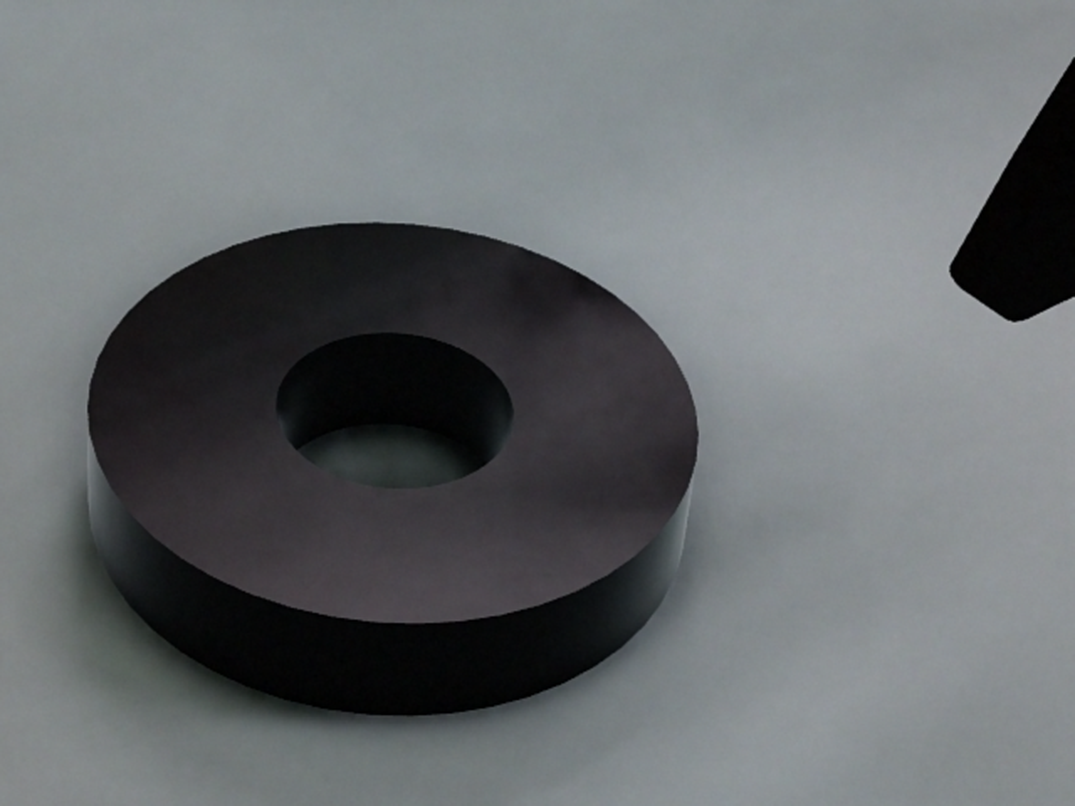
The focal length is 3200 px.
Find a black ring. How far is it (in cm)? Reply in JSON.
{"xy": [556, 355], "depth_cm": 43.7}
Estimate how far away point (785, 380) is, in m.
0.464
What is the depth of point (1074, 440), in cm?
45.9
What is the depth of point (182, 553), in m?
0.402
